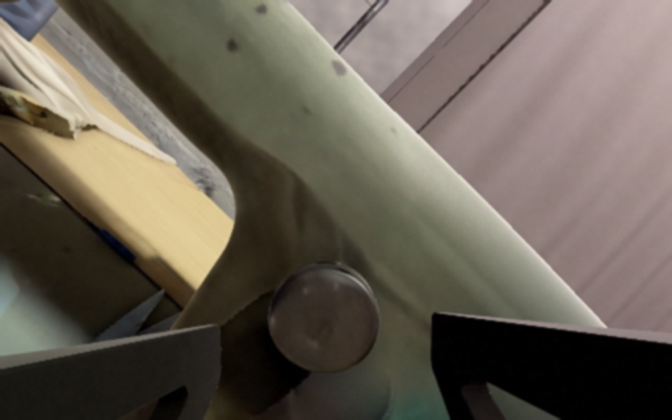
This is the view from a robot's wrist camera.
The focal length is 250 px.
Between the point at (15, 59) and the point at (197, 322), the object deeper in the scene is the point at (15, 59).
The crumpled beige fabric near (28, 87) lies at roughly 25 centimetres from the camera.
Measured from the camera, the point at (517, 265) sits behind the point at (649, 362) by 8 centimetres.
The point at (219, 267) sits 10 centimetres from the camera.
